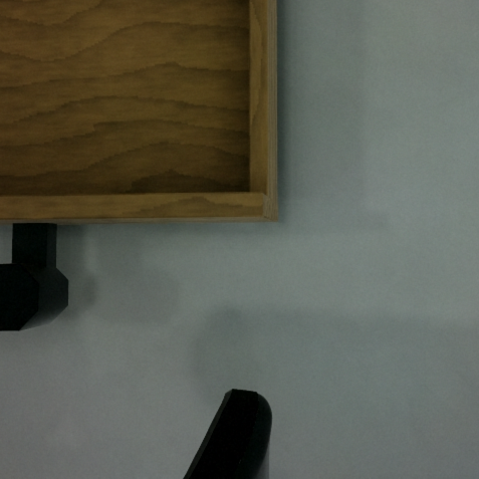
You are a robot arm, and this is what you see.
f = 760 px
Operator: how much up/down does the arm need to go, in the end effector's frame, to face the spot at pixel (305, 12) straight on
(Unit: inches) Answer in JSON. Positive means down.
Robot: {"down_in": -0.8}
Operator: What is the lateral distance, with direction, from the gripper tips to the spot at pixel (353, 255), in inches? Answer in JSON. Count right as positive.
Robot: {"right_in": -0.1}
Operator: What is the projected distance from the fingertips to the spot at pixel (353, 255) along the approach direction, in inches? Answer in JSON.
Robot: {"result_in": 3.4}
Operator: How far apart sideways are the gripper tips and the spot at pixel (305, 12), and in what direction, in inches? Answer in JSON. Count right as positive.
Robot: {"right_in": -0.6}
